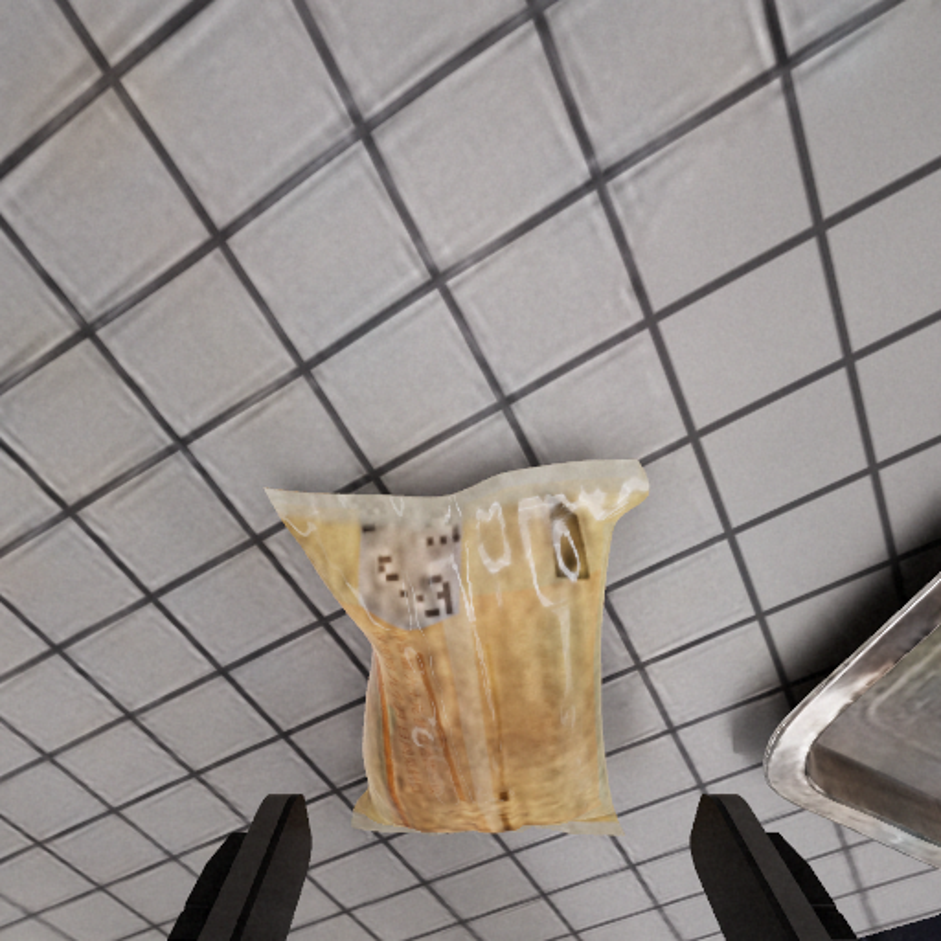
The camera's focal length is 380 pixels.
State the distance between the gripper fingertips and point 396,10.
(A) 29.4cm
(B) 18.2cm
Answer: (B) 18.2cm
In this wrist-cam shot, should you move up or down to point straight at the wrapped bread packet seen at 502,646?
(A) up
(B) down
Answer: (A) up
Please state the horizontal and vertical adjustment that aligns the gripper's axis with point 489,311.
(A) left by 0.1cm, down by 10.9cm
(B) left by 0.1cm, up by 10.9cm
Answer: (B) left by 0.1cm, up by 10.9cm
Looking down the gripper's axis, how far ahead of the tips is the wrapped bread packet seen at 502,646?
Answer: 2.1cm
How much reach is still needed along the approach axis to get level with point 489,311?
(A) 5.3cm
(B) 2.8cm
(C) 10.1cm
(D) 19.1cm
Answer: (A) 5.3cm
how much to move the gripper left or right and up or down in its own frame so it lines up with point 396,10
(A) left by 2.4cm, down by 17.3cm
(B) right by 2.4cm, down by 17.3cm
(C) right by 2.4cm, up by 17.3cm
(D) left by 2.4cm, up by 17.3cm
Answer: (D) left by 2.4cm, up by 17.3cm
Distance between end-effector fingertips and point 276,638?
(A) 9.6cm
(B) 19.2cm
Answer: (A) 9.6cm
